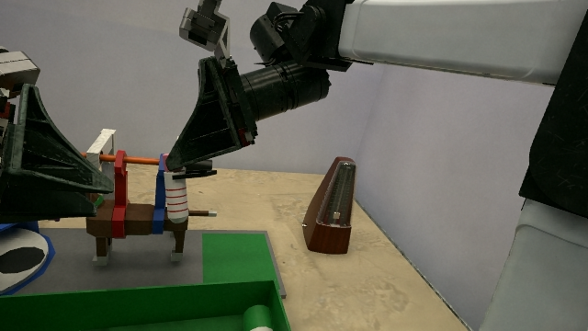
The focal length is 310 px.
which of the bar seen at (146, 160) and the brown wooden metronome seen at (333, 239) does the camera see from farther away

brown wooden metronome

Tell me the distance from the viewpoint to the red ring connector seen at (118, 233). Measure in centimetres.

45.9

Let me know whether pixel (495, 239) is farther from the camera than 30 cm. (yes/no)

yes

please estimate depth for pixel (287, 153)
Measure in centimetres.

96.2

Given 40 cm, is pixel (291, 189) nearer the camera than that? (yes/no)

no

